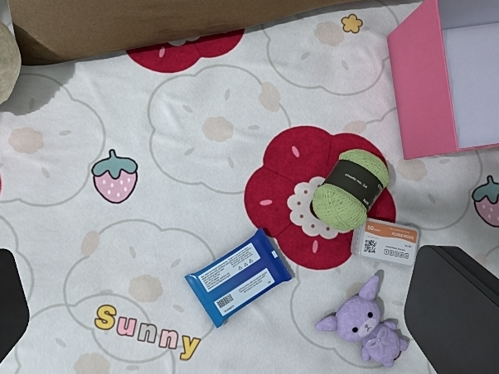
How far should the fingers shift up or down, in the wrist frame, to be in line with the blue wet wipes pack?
22.7 cm down
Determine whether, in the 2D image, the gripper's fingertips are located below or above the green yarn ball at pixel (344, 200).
below
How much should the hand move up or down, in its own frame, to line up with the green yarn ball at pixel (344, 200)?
11.2 cm down
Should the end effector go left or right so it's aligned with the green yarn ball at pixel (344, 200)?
right
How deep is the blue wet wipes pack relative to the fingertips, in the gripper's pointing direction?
29.8 cm
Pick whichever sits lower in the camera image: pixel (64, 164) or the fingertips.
the fingertips
